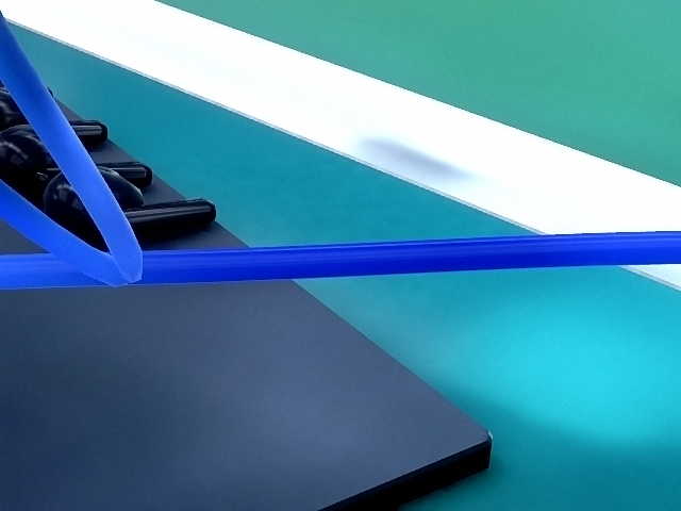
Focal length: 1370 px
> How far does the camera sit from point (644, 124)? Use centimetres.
40.0
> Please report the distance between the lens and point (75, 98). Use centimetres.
37.6
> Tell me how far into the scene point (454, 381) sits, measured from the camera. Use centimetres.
26.4
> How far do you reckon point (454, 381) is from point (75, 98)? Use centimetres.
16.1
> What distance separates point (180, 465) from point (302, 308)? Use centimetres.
5.5
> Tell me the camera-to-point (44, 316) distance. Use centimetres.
26.6
